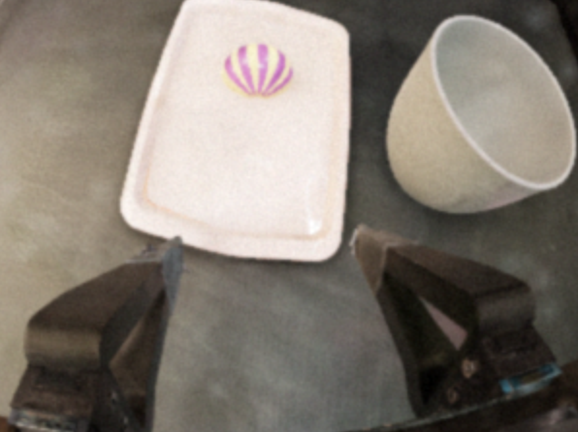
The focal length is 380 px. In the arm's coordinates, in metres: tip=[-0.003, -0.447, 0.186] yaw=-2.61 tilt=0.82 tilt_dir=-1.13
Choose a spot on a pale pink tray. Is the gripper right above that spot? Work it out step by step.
Pale pink tray: pixel (218, 196)
Spot straight below the gripper: (242, 272)
Gap right in the picture ≈ -0.015 m
Gap up in the picture ≈ 0.052 m
Picture right, in the arm's axes = (cos(yaw), sin(yaw)) = (cos(-2.61), sin(-2.61)) = (-0.862, -0.507)
Picture up, in the arm's axes = (-sin(yaw), cos(yaw)) = (0.507, -0.862)
Move = gap right * picture right + gap up * picture up = -0.015 * (-0.862, -0.507) + 0.052 * (0.507, -0.862) = (0.039, -0.037) m
New position = tip + move = (-0.003, -0.447) + (0.039, -0.037) = (0.036, -0.484) m
Distance to move = sqrt(0.039^2 + (-0.037)^2) = 0.054 m
Lined up (within 0.02 m)? 0.054 >= 0.02, so no
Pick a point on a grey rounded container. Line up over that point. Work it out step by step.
Grey rounded container: pixel (493, 148)
Spot straight below the gripper: (242, 272)
Gap right in the picture ≈ 0.206 m
Gap up in the picture ≈ 0.083 m
Picture right, in the arm's axes = (cos(yaw), sin(yaw)) = (cos(-2.61), sin(-2.61)) = (-0.862, -0.507)
Picture up, in the arm's axes = (-sin(yaw), cos(yaw)) = (0.507, -0.862)
Move = gap right * picture right + gap up * picture up = 0.206 * (-0.862, -0.507) + 0.083 * (0.507, -0.862) = (-0.135, -0.176) m
New position = tip + move = (-0.003, -0.447) + (-0.135, -0.176) = (-0.138, -0.623) m
Distance to move = sqrt((-0.135)^2 + (-0.176)^2) = 0.222 m
Already lined up (within 0.02 m)? 0.222 >= 0.02, so no
